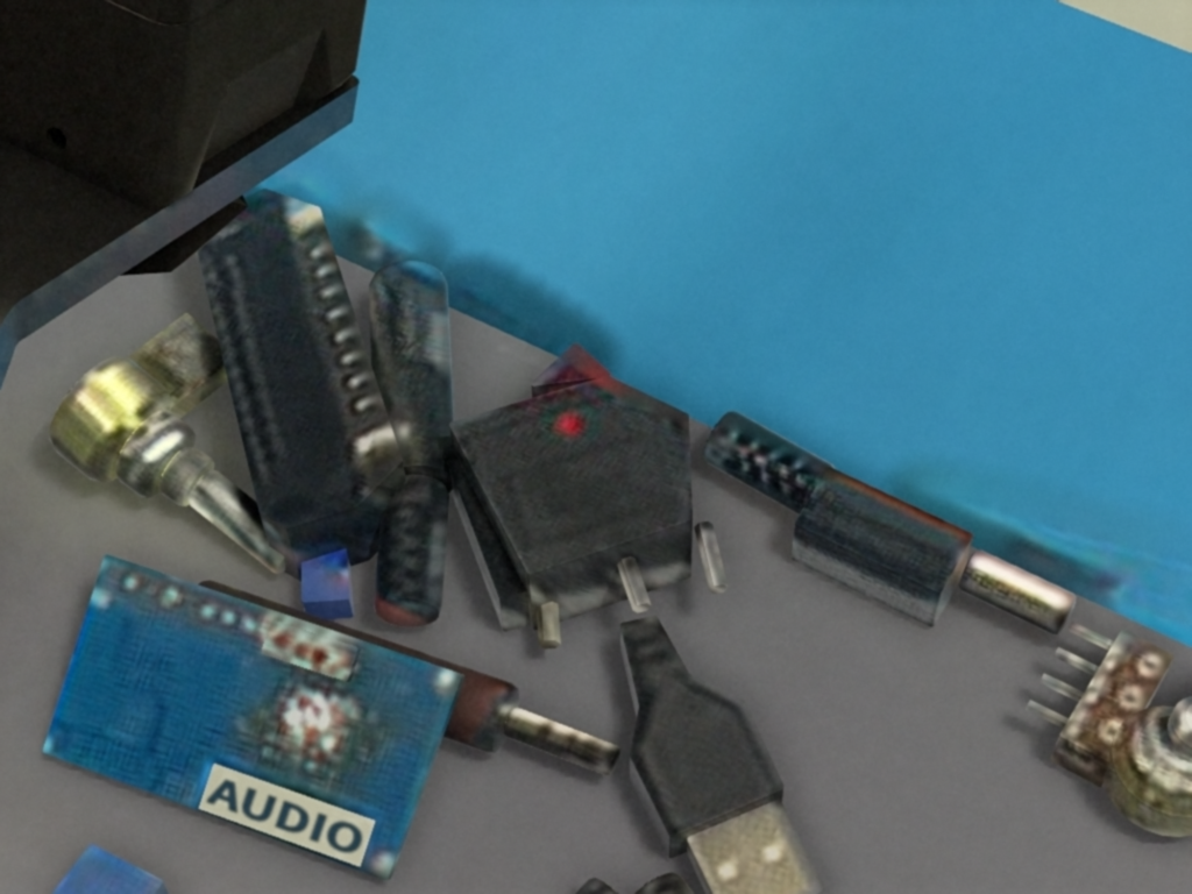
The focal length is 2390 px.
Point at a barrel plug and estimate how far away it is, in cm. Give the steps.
Position in the image: (877, 524)
Endpoints: (703, 454), (1054, 635)
Apparent span = √((1054 - 703)² + (635 - 454)²) = 395 px
Physical span ≈ 4.9 cm
Depth = focal length × physical span / apparent span = 2390 × 4.9 / 395 = 29.6 cm
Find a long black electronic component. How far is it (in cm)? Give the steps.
Position in the image: (334, 472)
Endpoints: (232, 399), (368, 359)
Apparent span = √((368 - 232)² + (399 - 359)²) = 142 px
Physical span ≈ 1.8 cm
Depth = focal length × physical span / apparent span = 2390 × 1.8 / 142 = 30.3 cm
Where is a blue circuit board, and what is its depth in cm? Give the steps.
Position in the image: (336, 768)
Endpoints: (72, 656), (427, 778)
Apparent span = √((427 - 72)² + (778 - 656)²) = 375 px
Physical span ≈ 4.7 cm
Depth = focal length × physical span / apparent span = 2390 × 4.7 / 375 = 30.0 cm
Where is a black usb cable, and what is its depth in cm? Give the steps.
Position in the image: (683, 789)
Endpoints: (639, 796), (762, 740)
Apparent span = √((762 - 639)² + (796 - 740)²) = 135 px
Physical span ≈ 1.6 cm
Depth = focal length × physical span / apparent span = 2390 × 1.6 / 135 = 28.3 cm
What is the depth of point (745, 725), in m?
0.283
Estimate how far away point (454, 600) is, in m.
0.302
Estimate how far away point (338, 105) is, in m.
0.170
